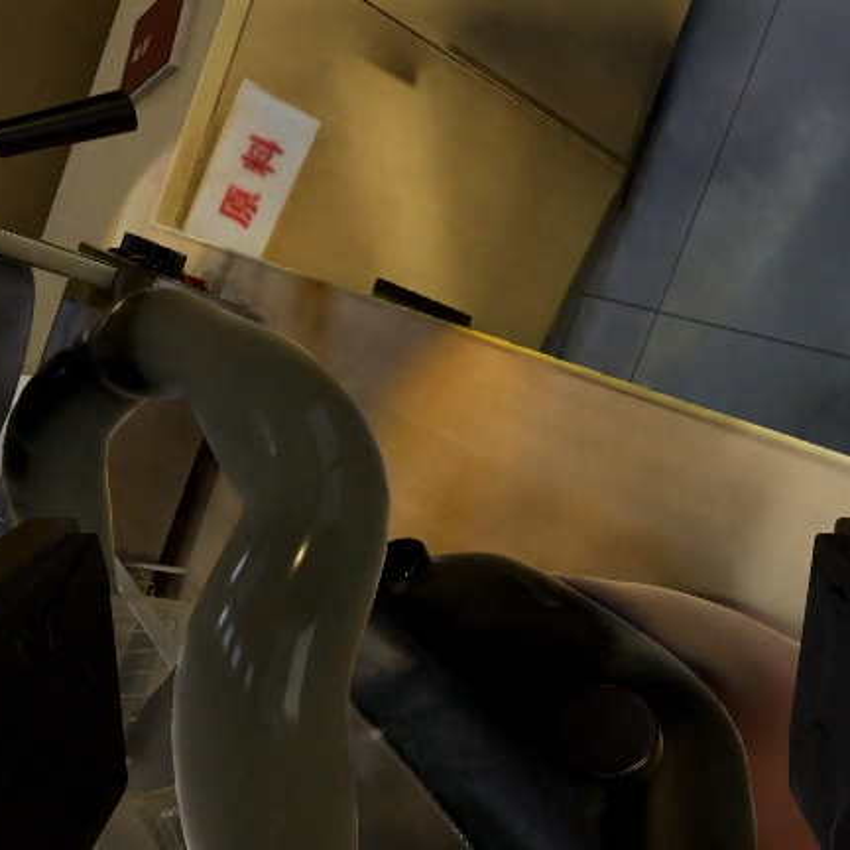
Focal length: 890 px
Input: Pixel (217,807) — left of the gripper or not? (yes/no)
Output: yes
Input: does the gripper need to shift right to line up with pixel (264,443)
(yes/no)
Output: no
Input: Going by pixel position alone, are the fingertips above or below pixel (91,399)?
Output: The fingertips appear below pixel (91,399) in the image.
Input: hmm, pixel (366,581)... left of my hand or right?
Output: Pixel (366,581)? left.
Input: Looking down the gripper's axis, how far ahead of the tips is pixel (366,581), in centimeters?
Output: 4.4 centimeters more.
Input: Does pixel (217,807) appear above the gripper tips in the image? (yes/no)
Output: No.
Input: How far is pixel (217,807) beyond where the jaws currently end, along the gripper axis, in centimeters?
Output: Roughly 2.7 centimeters ahead of the tips.
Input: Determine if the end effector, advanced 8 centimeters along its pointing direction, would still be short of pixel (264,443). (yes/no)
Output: no
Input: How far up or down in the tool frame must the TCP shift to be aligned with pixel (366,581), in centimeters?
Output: You'd move 1.3 centimeters down.
